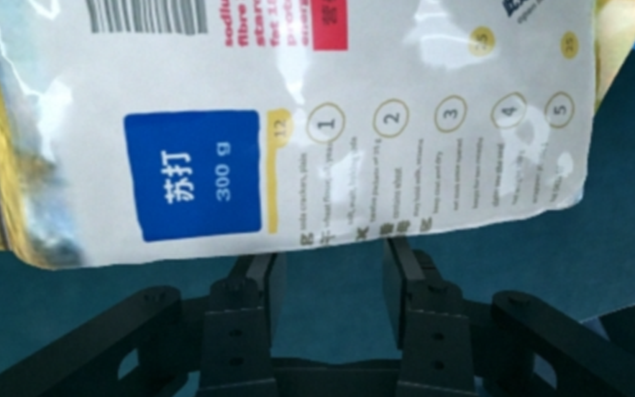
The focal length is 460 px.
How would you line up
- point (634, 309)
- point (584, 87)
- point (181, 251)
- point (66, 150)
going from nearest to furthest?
point (66, 150)
point (181, 251)
point (584, 87)
point (634, 309)

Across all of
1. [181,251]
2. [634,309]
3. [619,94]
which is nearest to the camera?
[181,251]

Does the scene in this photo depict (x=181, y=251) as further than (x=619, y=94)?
No

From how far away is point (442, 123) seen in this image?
14.2cm

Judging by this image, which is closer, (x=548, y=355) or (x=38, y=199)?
(x=548, y=355)

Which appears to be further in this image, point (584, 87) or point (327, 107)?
point (584, 87)

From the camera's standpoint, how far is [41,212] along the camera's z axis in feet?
0.38

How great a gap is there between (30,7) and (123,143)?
0.03m

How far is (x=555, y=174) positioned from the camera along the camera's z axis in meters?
0.16

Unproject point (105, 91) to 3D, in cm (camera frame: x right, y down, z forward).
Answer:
(-4.9, -2.5, 10.7)

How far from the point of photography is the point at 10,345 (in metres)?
0.23

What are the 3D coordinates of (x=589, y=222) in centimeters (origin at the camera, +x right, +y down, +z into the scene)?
(20.9, 1.8, 34.9)

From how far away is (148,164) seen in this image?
11.6 centimetres

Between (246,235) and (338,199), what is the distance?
1.14 inches

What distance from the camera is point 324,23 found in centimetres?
11.7

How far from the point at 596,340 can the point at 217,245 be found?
0.10 metres

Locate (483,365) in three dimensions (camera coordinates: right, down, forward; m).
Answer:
(0.040, 0.040, 0.110)

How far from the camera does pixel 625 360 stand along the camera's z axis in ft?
0.28

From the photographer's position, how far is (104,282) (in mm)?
241

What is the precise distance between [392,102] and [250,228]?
5.5cm

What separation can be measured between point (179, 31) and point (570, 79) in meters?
0.12

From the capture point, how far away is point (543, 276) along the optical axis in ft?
1.15

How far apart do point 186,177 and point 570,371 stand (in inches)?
3.86
